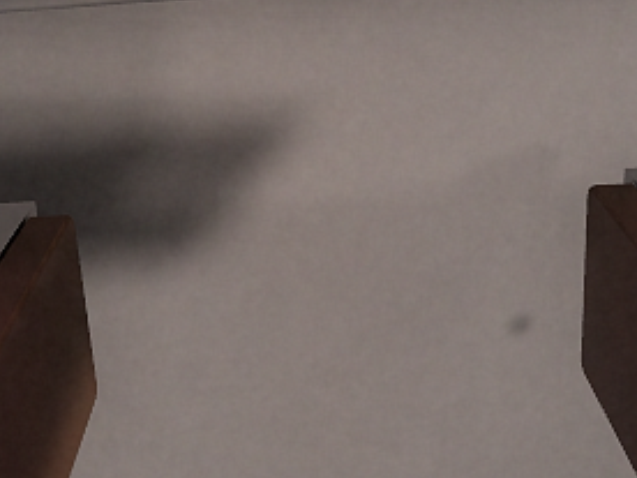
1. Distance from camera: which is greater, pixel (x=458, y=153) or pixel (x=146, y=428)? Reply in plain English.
My answer is pixel (x=146, y=428).
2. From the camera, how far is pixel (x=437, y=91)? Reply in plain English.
Its depth is about 9.4 cm.
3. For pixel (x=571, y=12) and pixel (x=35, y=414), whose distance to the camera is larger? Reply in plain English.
The farther one is pixel (x=571, y=12).
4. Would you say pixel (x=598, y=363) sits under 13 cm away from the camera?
yes
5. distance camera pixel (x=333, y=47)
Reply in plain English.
It's roughly 9.0 cm from the lens.
